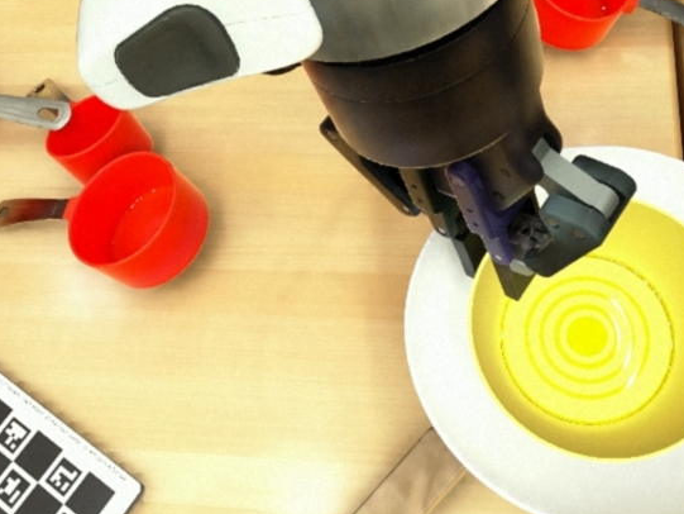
estimated depth of the point at <62, 209>: 45.4 cm
estimated depth of the point at <515, 153>: 24.3 cm
estimated depth of the point at <390, 420>: 39.8 cm
estimated depth of the point at <290, 486>: 39.4 cm
estimated depth of the point at <61, 328>: 45.6 cm
estimated depth of the point at <324, 258>: 44.3 cm
